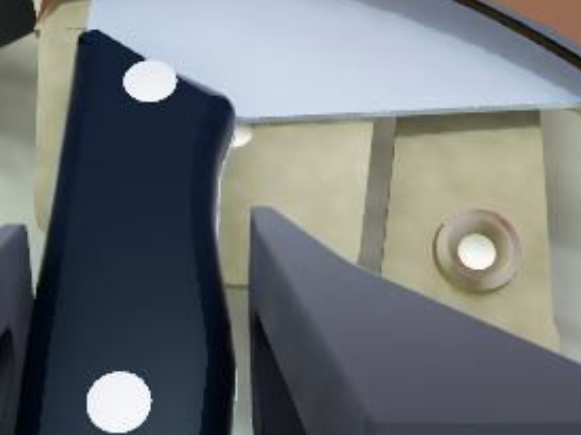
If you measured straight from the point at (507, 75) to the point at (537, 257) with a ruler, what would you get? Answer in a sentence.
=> Measured in 3D, the distance from the point at (507, 75) to the point at (537, 257) is 0.028 m.
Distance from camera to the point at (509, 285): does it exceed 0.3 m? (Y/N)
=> N
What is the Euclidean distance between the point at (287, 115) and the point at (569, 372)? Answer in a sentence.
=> The distance separating the point at (287, 115) and the point at (569, 372) is roughly 0.093 m.
